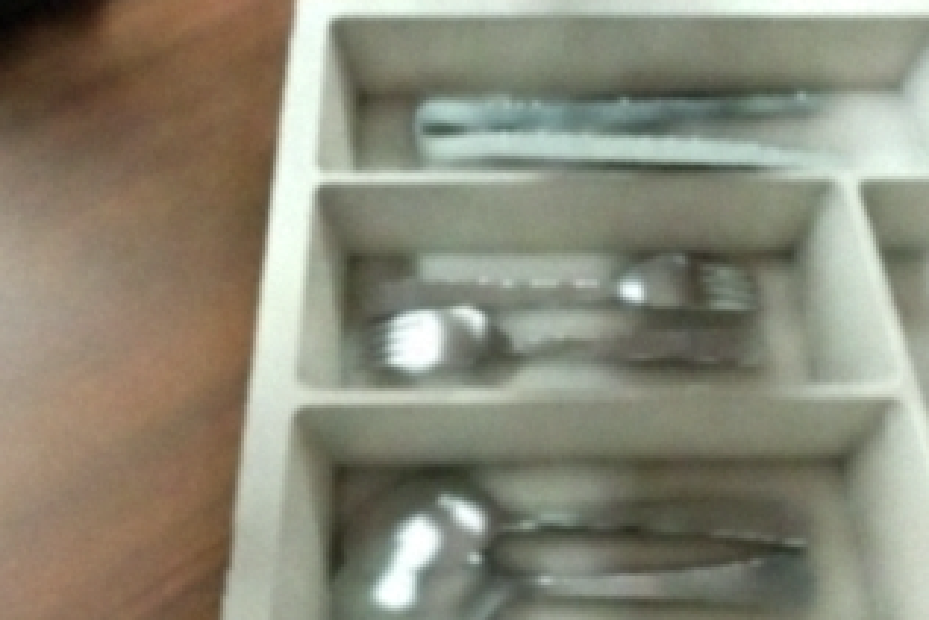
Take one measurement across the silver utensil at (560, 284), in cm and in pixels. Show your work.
Actual span ~ 18.3 cm
Opposite edges: (364, 288), (752, 282)
Span in pixels = sqrt((752 - 364)**2 + (288 - 282)**2) = 388 px
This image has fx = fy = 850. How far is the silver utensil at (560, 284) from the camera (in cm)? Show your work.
Depth = focal length * actual span / span in pixels = 850 * 18.3 / 388 = 40.1 cm
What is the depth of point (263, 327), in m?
0.34
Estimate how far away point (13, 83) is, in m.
0.47
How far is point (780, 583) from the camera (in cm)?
33.7
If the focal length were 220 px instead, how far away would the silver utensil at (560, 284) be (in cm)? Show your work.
Depth = focal length * actual span / span in pixels = 220 * 18.3 / 388 = 10.4 cm
